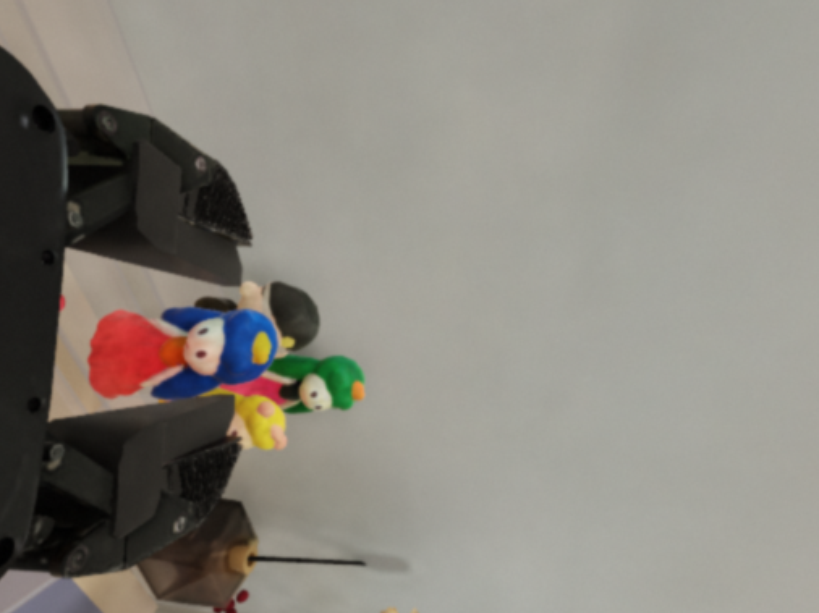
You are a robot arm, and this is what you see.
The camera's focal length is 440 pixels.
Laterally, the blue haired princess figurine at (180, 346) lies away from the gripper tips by 35 mm to the left.
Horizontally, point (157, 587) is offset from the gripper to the left.
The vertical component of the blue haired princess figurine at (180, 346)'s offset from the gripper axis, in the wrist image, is 3 mm down.
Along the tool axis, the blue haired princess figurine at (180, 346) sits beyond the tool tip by 14 mm.
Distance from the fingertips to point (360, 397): 103 mm.
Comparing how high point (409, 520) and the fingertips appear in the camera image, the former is lower.
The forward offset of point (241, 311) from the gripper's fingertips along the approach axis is 15 mm.
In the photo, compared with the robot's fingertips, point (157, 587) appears lower.
